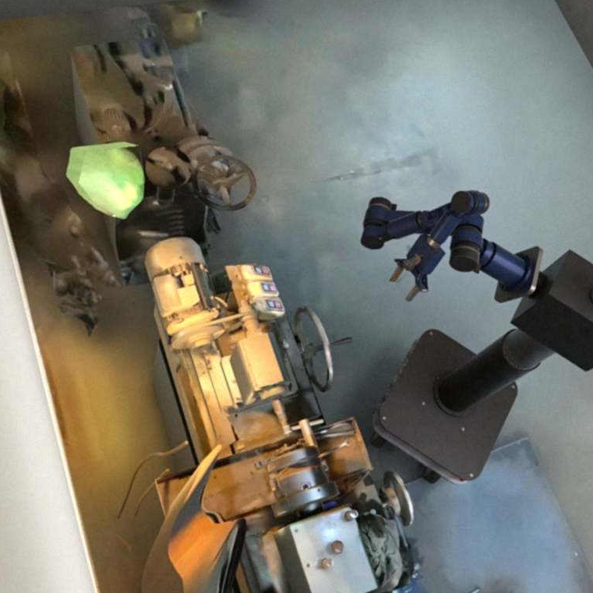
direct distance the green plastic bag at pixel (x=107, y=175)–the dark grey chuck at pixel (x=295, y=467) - 125cm.
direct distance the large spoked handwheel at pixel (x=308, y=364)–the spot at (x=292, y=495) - 72cm.
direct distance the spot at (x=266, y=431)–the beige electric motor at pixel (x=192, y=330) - 43cm.
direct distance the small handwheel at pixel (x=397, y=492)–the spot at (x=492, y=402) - 93cm.
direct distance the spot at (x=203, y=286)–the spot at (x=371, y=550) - 95cm.
